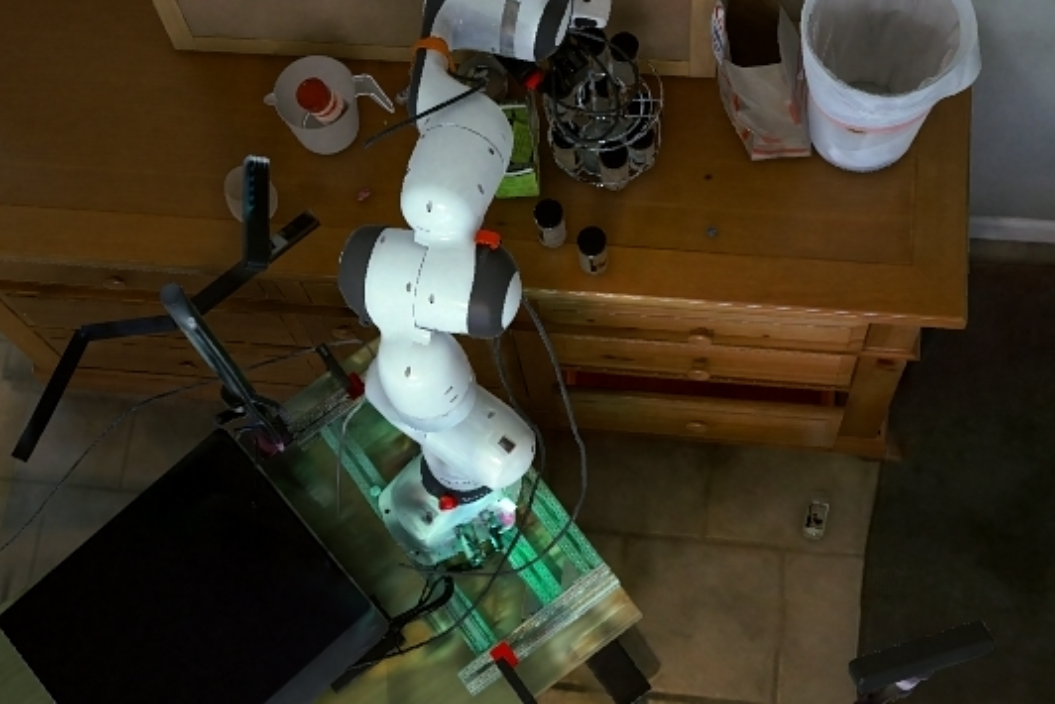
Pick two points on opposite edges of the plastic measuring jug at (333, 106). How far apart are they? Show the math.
Real size ≈ 14.9 cm
Edges: (293, 62), (356, 132)
Apparent size = sqrt((356 - 293)^2 + (132 - 62)^2) = 94 px
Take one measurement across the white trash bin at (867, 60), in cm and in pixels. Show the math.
Real size ≈ 23.9 cm
Edges: (803, 65), (979, 49)
Apparent size = sqrt((979 - 803)^2 + (65 - 49)^2) = 177 px
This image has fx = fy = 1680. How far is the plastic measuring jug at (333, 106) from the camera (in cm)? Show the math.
Depth = focal length * real size / apparent size = 1680 * 14.9 / 94 = 266.3 cm
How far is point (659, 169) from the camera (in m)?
2.656
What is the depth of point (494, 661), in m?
2.491
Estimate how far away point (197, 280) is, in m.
2.866
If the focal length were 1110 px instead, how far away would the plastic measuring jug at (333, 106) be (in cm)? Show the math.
Depth = focal length * real size / apparent size = 1110 * 14.9 / 94 = 175.9 cm
